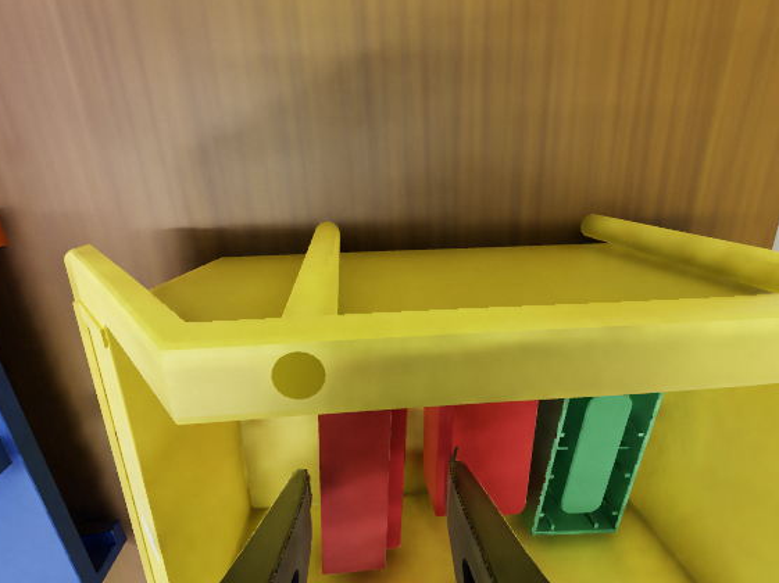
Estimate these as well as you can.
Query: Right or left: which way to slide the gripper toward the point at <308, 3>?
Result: left
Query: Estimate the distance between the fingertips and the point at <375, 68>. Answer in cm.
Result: 11.0 cm
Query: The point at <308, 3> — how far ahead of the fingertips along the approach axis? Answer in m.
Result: 0.053 m
